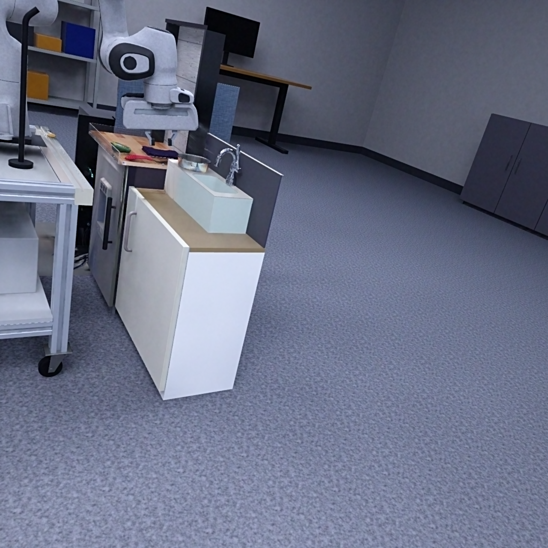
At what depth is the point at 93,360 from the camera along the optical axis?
1.374 meters

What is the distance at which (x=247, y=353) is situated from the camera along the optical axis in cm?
158.6

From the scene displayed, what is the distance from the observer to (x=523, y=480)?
1323mm

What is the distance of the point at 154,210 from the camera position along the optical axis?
1.307 metres

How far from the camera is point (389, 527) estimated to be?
1.079 meters

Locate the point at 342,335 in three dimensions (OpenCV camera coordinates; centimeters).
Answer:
(25.5, 23.0, 184.4)

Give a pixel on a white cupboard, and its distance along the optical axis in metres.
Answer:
[151, 294], 1.308 metres

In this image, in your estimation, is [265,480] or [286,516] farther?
[265,480]

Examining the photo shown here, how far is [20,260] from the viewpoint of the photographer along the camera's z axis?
121.6 cm

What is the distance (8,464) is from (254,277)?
0.667 m

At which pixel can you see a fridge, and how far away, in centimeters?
[99,267], 168.9 centimeters

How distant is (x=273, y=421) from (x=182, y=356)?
11.77 inches

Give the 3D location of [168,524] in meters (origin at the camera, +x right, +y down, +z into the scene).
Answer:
(-0.206, 0.486, 0.964)

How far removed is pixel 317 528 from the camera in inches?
40.71

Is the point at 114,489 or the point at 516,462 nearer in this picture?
the point at 114,489

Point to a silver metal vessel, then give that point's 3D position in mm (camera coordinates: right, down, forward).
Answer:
(187, 162), at (-239, -308, 1375)

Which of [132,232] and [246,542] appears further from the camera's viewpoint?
[132,232]

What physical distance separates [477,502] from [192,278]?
88.0 centimetres

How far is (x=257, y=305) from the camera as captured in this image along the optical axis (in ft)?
6.263

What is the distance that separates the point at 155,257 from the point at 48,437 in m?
0.484
